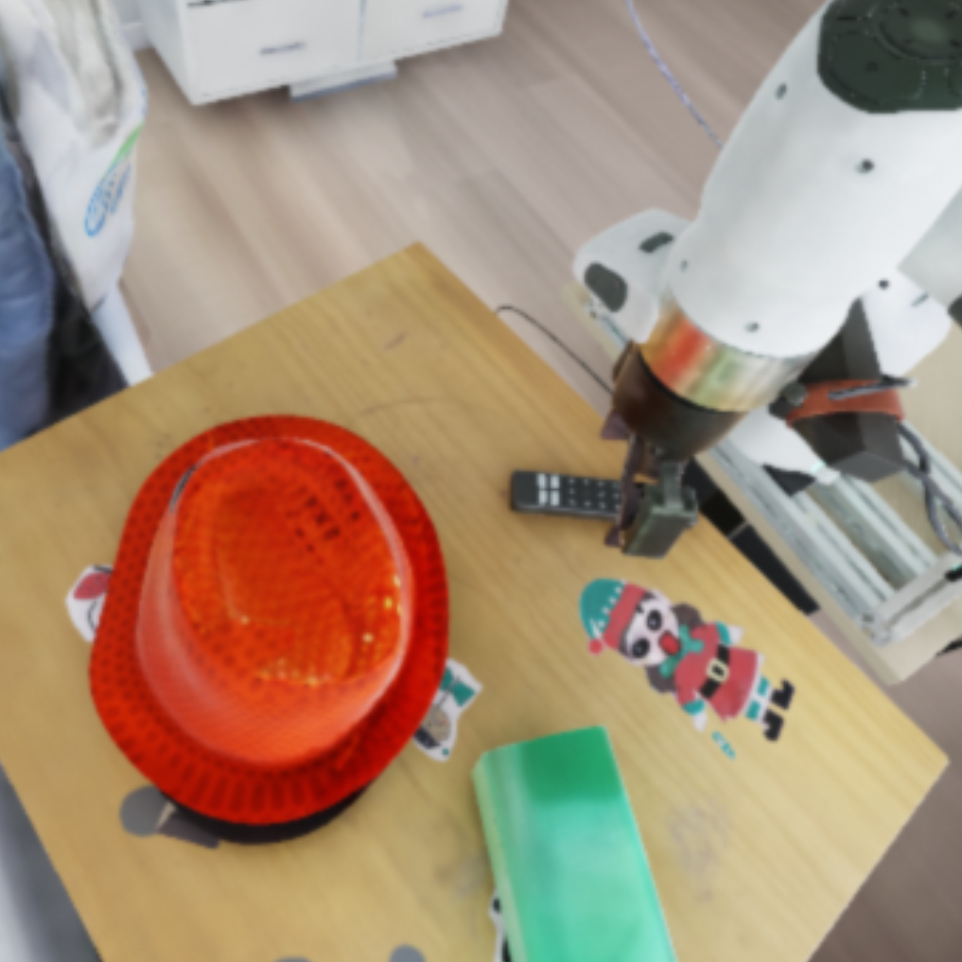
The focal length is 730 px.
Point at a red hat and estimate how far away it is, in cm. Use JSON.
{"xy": [293, 690], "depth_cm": 35.0}
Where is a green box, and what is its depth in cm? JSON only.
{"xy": [588, 864], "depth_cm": 37.7}
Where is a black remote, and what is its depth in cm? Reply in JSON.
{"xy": [560, 495], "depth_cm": 56.6}
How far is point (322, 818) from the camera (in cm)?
43.4
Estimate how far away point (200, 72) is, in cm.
205.1
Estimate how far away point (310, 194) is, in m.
2.080
